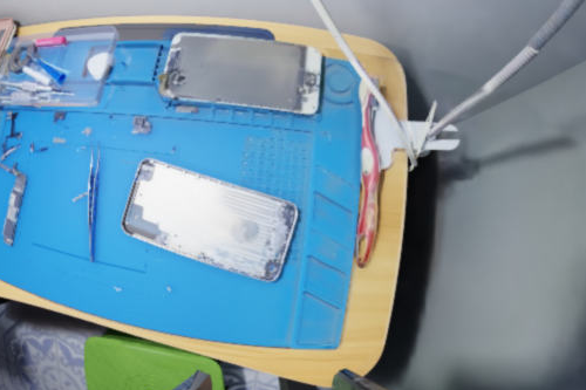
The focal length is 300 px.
how far left right up down to get on the phone screen assembly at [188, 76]
[centimeters]
=> 7.2 cm left, 9.9 cm up
how far left right up down to get on the gooseneck lamp at [457, 113]
[centimeters]
=> 15.7 cm right, 8.0 cm up
how far left right up down to get on the clear plastic tool box at [94, 39]
[centimeters]
=> 19.2 cm left, 15.2 cm up
how far left right up down to get on pixel [254, 34]
[centimeters]
=> 0.7 cm left, 14.4 cm up
how far left right up down to get on pixel [40, 40]
[centimeters]
=> 27.2 cm left, 16.4 cm up
